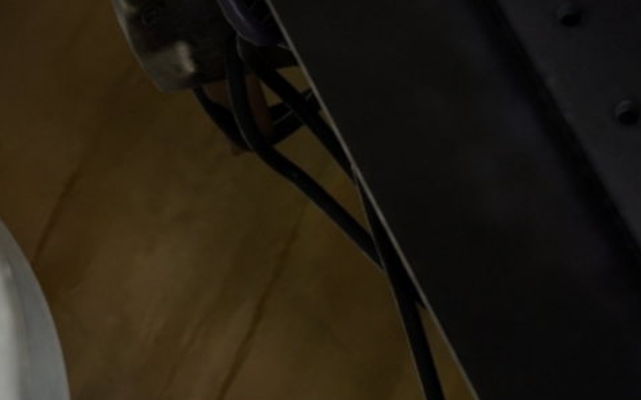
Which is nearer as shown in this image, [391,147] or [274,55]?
[391,147]

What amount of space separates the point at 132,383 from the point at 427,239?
79.5cm

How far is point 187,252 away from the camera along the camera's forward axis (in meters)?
1.107

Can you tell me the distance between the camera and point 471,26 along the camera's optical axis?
0.327 metres

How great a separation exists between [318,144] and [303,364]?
0.170m

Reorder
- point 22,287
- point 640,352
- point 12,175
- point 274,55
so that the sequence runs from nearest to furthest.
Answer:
point 640,352 < point 274,55 < point 22,287 < point 12,175

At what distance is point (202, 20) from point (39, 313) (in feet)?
1.038

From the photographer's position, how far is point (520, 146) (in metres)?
0.317

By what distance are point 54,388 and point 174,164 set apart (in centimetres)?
45.9

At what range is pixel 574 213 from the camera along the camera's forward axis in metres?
0.311

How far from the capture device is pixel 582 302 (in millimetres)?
305

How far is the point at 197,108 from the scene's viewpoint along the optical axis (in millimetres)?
1141

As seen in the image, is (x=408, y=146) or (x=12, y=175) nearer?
(x=408, y=146)

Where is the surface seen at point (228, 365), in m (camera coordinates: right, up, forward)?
(-0.068, -0.122, 1.076)

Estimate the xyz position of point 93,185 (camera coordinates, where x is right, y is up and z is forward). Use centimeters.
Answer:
(-17.5, 1.1, 113.2)

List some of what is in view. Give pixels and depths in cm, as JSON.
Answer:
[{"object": "black tubes", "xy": [287, 169], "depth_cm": 46.2}]

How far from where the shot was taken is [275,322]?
1082 millimetres

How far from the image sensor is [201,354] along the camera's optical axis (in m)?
1.081
